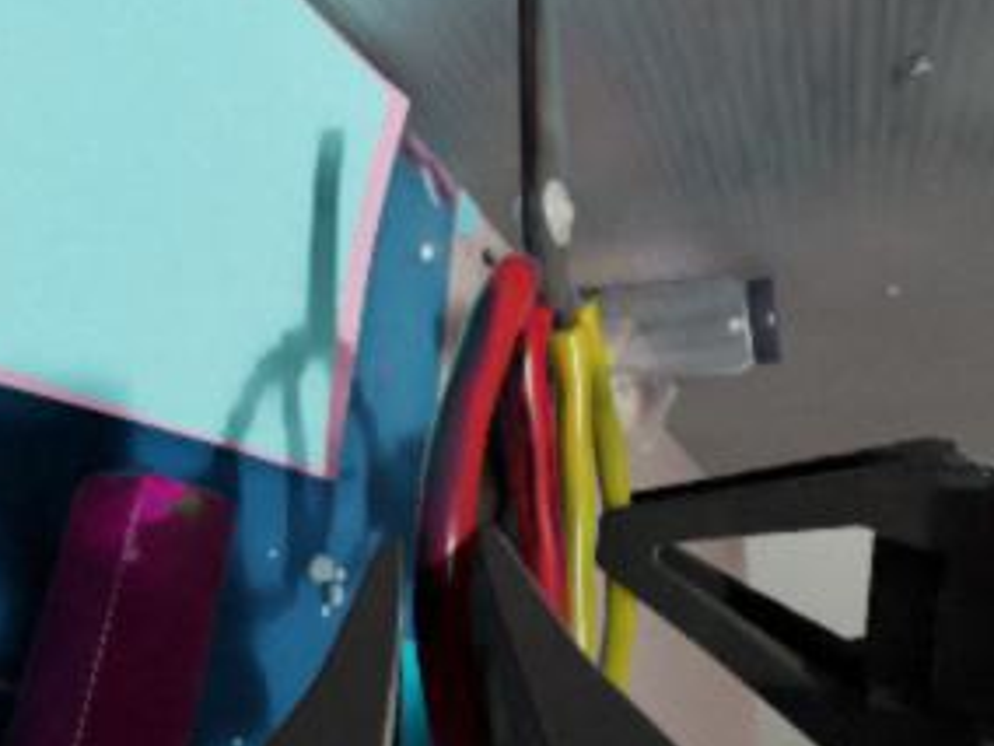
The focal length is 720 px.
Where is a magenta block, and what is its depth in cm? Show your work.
Pixel: (110, 621)
Endpoints: (38, 623), (202, 670)
Size in the image = sqrt((202 - 38)^2 + (670 - 623)^2) = 171 px
Physical size ≈ 5.0 cm
Distance = focal length * physical size / size in the image = 720 * 5.0 / 171 = 21.1 cm
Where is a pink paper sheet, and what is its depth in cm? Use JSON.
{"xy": [369, 218], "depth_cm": 38.1}
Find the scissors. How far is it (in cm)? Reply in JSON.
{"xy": [544, 467], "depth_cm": 13.6}
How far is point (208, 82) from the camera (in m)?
0.289
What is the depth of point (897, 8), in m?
0.324
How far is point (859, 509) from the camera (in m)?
0.145
